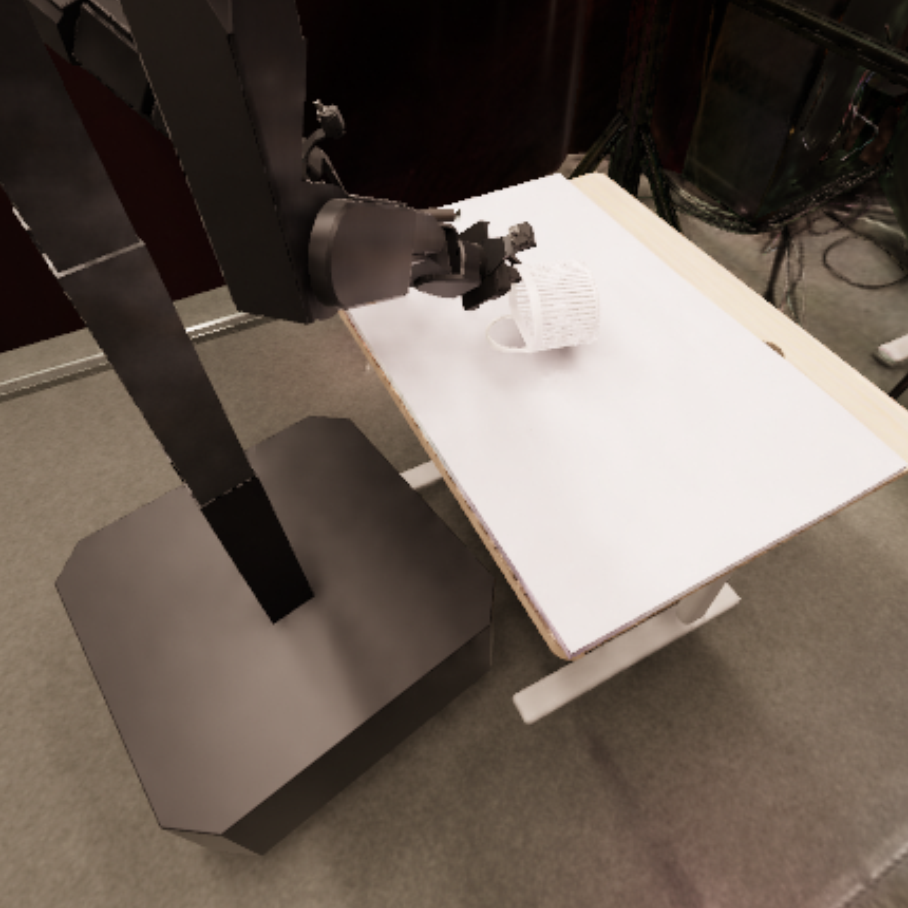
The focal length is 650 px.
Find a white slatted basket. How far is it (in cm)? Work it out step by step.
Position in the image: (537, 296)
Edges: (542, 261), (542, 350)
Span in pixels = 350 - 261 = 89 px
Real span ≈ 11.9 cm
Depth = focal length × real span / span in pixels = 650 × 11.9 / 89 = 86.9 cm
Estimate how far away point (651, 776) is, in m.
1.156
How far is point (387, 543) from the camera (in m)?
1.179
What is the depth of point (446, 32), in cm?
172.4
